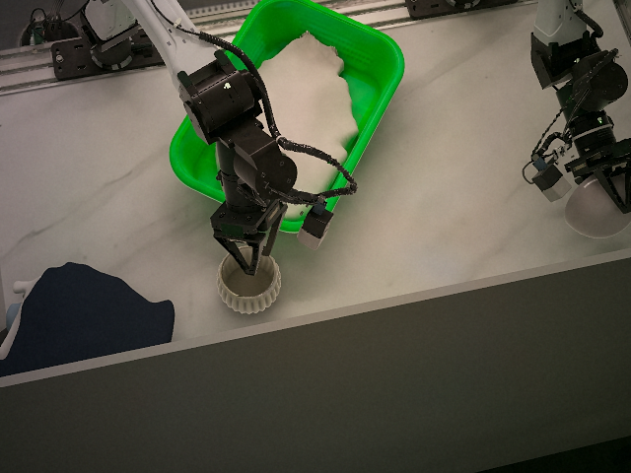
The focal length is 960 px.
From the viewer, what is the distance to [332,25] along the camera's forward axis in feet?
5.063

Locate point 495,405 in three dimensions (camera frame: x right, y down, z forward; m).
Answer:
(0.163, 0.153, 0.867)

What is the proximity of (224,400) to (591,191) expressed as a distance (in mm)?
937

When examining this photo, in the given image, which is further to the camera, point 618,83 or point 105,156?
point 105,156

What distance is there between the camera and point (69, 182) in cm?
151.2

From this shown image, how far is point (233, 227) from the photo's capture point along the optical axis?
3.967ft

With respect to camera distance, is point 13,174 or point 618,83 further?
point 13,174

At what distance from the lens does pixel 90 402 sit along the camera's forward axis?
53.0cm

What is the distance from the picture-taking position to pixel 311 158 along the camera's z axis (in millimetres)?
1477

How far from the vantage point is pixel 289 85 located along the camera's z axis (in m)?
1.538

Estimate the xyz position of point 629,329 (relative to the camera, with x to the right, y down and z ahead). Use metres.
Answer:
(0.224, 0.066, 0.684)

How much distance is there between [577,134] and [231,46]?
1.809ft

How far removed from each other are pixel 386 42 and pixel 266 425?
93.8 cm

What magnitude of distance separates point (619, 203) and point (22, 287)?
870 millimetres

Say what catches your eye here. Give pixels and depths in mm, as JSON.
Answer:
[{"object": "pale purple bowl", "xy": [592, 201], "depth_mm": 1397}]

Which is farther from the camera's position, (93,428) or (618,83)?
(618,83)

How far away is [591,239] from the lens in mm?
1518

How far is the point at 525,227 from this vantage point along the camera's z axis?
1.521 meters
